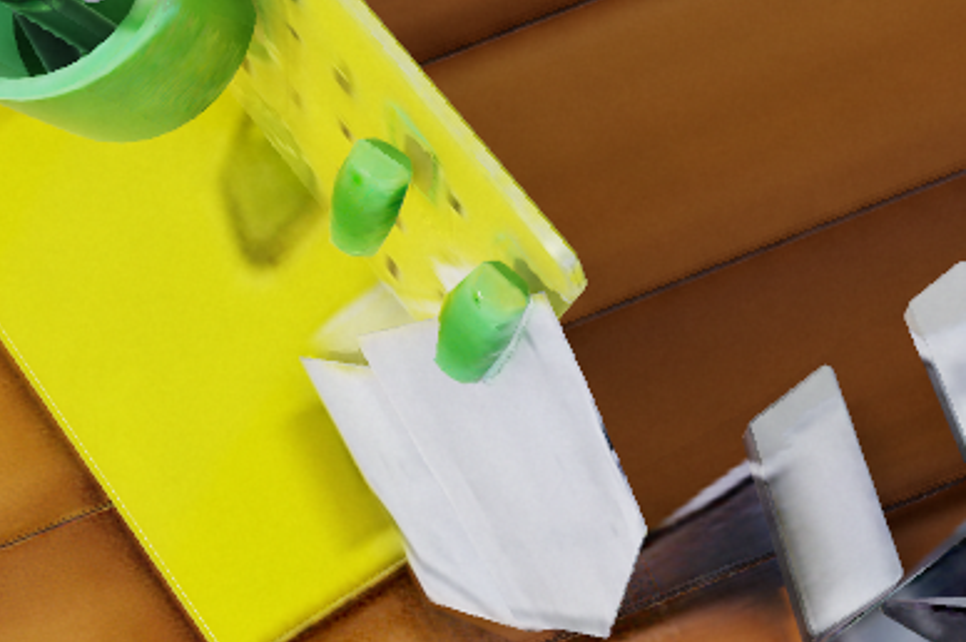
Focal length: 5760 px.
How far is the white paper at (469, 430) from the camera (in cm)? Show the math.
True span ≈ 8.4 cm
Opposite edges: (419, 321), (560, 629)
Apparent span = sqrt((560 - 419)^2 + (629 - 321)^2) = 339 px
Distance = focal length * true span / apparent span = 5760 * 8.4 / 339 = 142.7 cm
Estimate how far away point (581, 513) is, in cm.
133.1
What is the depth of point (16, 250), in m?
1.454
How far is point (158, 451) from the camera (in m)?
1.441
